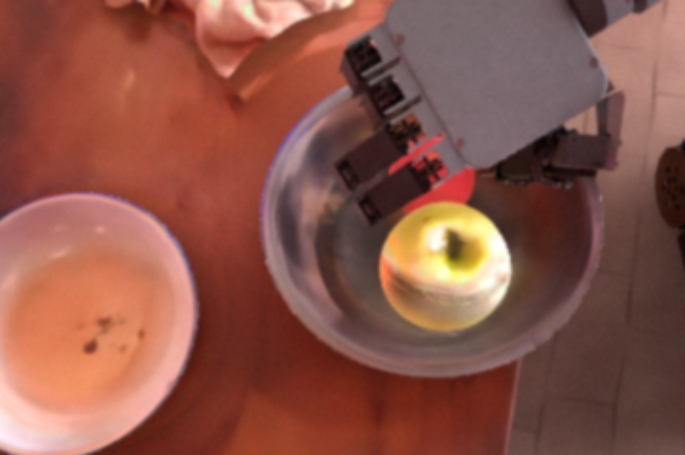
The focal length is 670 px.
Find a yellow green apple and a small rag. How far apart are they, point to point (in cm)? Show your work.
Yellow green apple: at (439, 281), depth ≈ 41.7 cm
Small rag: at (215, 2), depth ≈ 56.5 cm
Gap in the image plane ≈ 28.7 cm
Depth gap = 56.5 - 41.7 = 14.8 cm
Total distance = √(gap in the image plane² + depth gap²) = √(28.7² + 14.8²) = 32.3 cm
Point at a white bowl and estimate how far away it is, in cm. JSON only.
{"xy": [88, 355], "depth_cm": 50.9}
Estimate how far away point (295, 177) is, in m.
0.488
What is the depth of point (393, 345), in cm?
46.5
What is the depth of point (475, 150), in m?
0.379
